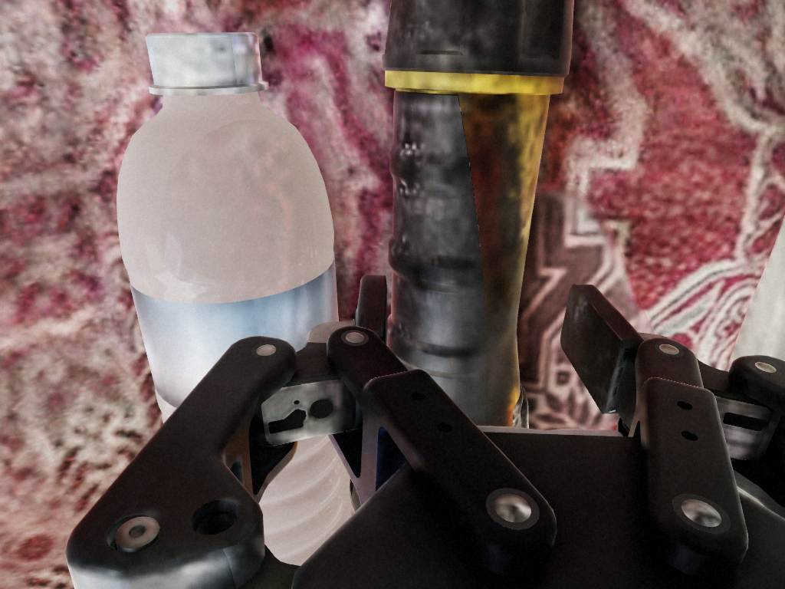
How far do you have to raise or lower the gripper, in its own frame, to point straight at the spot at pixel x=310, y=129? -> 5.0 cm up
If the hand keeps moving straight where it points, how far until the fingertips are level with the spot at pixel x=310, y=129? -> about 2.2 cm
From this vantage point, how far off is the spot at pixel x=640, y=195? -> about 16.8 cm
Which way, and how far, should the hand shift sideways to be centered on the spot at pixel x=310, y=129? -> 5.0 cm to the left
